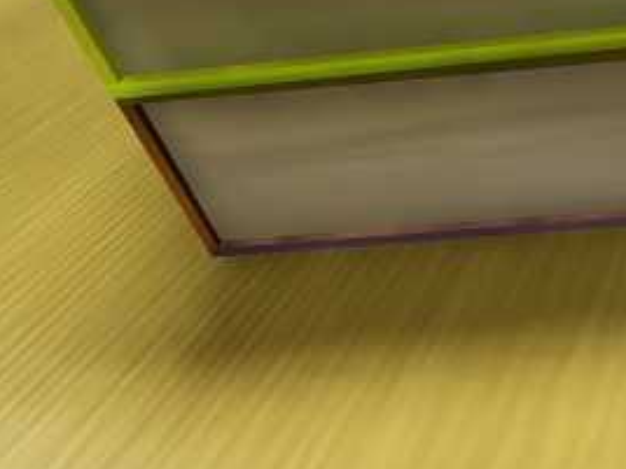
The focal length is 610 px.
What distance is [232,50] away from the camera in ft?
0.381

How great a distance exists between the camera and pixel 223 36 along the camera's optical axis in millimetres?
115

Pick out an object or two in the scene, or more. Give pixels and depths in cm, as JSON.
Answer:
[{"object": "dark book", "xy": [332, 157], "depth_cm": 12.9}]

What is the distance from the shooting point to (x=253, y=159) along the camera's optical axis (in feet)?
0.438

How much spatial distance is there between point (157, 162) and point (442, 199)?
2.17 inches

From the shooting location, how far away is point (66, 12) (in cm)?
11.6

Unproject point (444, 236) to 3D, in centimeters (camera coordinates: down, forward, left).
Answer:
(-0.1, 13.2, -2.9)

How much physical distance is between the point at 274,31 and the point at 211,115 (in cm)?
2.4

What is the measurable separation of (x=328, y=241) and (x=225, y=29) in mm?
47

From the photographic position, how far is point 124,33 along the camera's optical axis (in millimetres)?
119

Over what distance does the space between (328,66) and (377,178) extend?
0.026m

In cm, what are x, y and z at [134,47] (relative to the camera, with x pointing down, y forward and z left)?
(-3.1, 12.0, 2.6)

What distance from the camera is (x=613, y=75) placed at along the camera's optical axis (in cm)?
10.2

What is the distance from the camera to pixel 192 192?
14.3cm

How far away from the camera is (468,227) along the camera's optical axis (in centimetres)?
13.0
